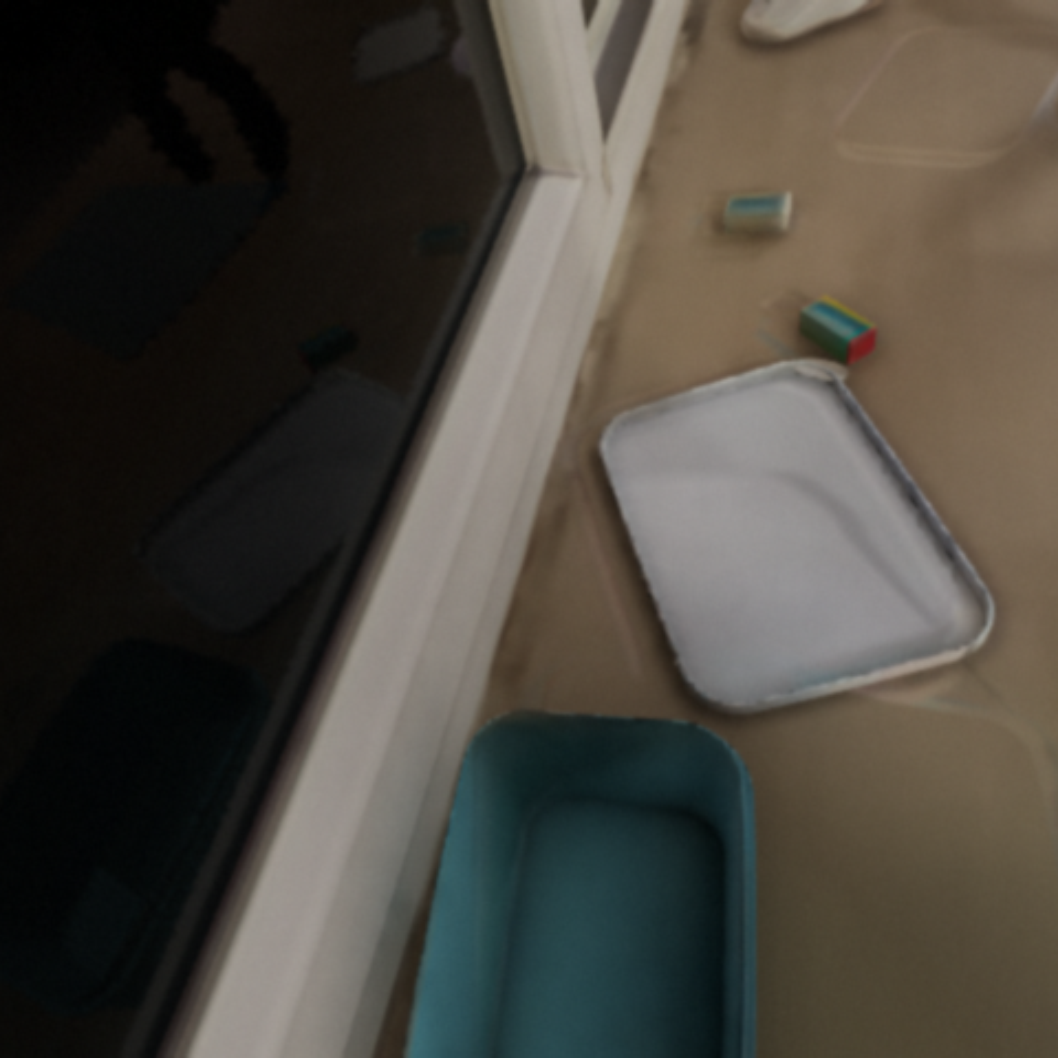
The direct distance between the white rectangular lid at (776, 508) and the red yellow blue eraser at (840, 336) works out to 10.3 centimeters.
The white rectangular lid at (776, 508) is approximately 12.4 centimeters in width.
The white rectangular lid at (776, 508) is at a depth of 38.4 centimeters.
